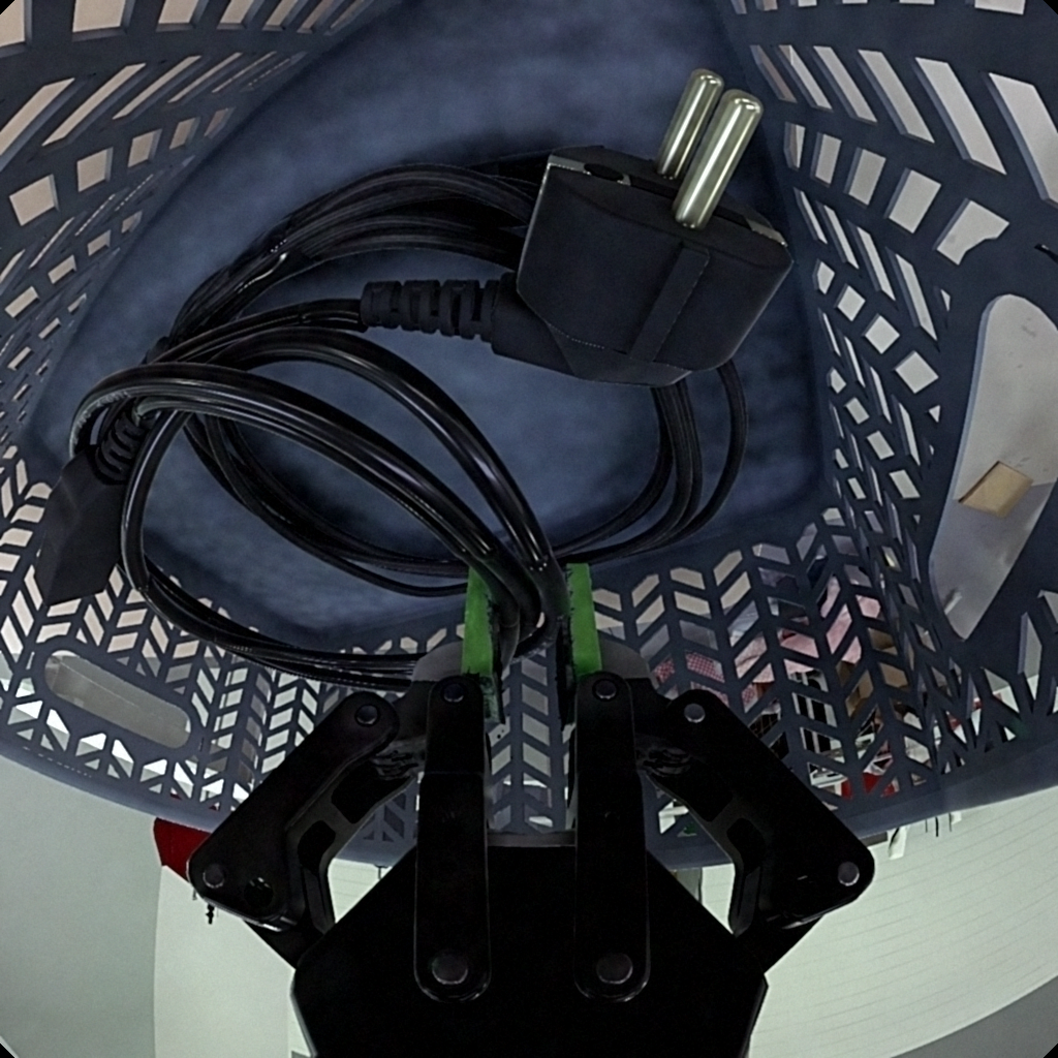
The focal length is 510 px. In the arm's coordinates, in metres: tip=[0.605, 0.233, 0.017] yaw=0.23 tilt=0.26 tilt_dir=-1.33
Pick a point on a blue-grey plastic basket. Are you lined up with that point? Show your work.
Blue-grey plastic basket: pixel (336, 76)
Spot straight below the gripper: (529, 471)
Error right in the picture ≈ -0.042 m
Error up in the picture ≈ 0.127 m
Picture right, in the arm's axes = (cos(yaw), sin(yaw)) = (cos(0.23), sin(0.23)) = (0.974, 0.228)
Picture up, in the arm's axes = (-sin(yaw), cos(yaw)) = (-0.228, 0.974)
Move = error right * picture right + error up * picture up = -0.042 * (0.974, 0.228) + 0.127 * (-0.228, 0.974) = (-0.070, 0.114) m
Goal = tip + move = (0.605, 0.233) + (-0.070, 0.114) = (0.535, 0.347) m
Length of the move = sqrt((-0.070)^2 + 0.114^2) = 0.134 m
Lined up (within 0.02 m)? 0.134 >= 0.02, so no
